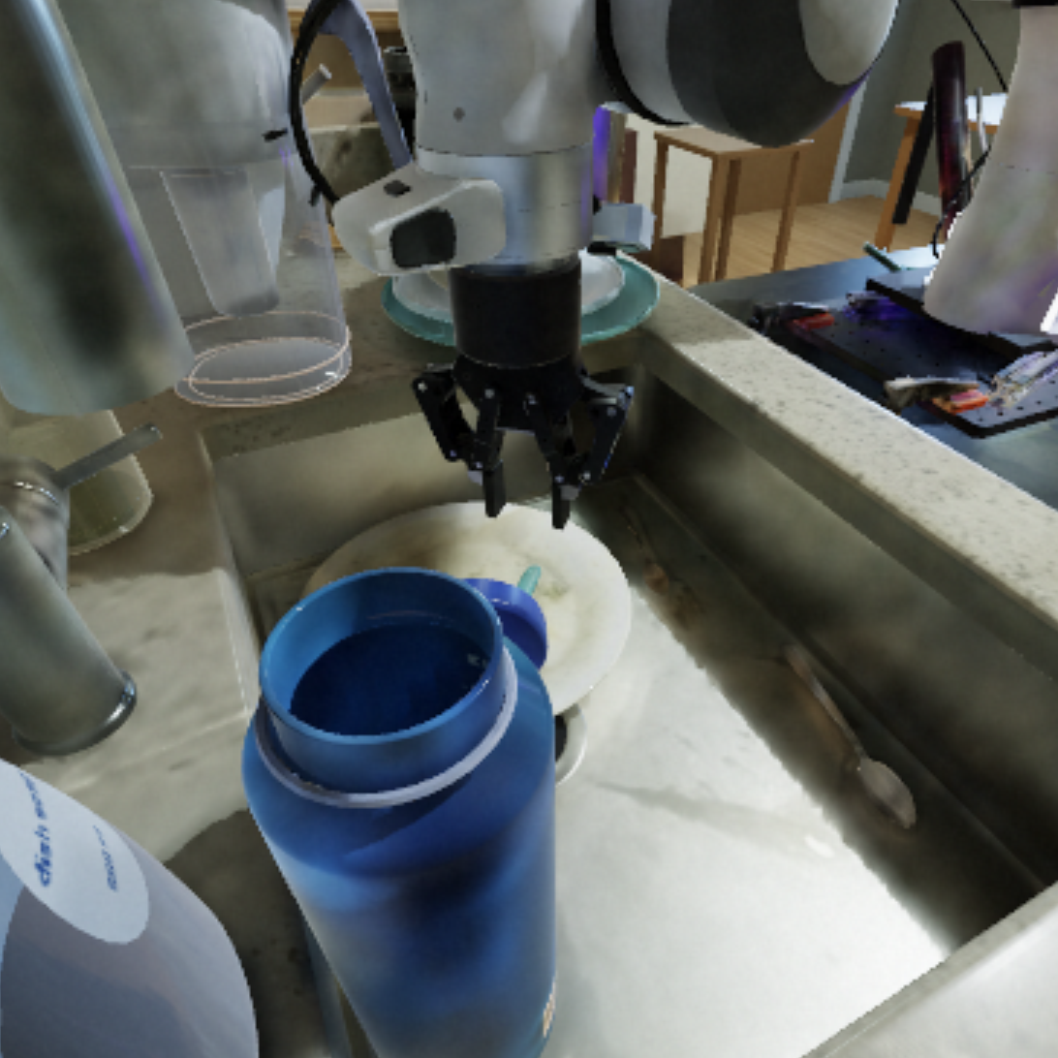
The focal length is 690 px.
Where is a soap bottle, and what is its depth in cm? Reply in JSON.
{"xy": [103, 1050], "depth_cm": 15.1}
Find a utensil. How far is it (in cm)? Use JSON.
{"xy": [879, 777], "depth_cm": 47.5}
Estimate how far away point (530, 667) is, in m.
0.230
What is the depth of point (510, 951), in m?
0.244
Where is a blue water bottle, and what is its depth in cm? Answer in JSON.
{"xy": [431, 919], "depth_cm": 20.4}
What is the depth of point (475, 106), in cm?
30.0
